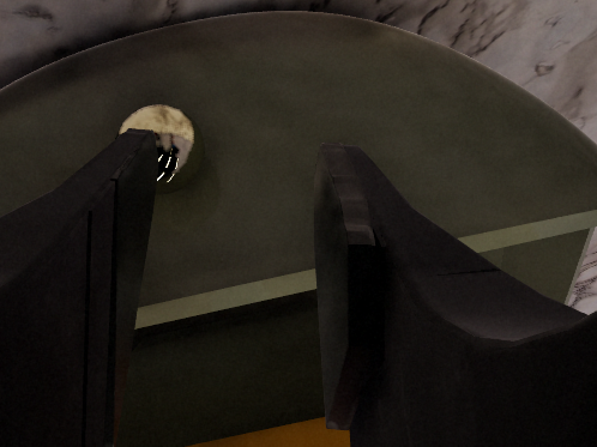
Operator: How far is pixel 151,74 from my fingertips?
Options: 87 mm | 62 mm | 44 mm
Robot: 87 mm
Operator: Fingertips: closer than 120 mm to pixel 260,62?
Options: Yes | No
Robot: Yes
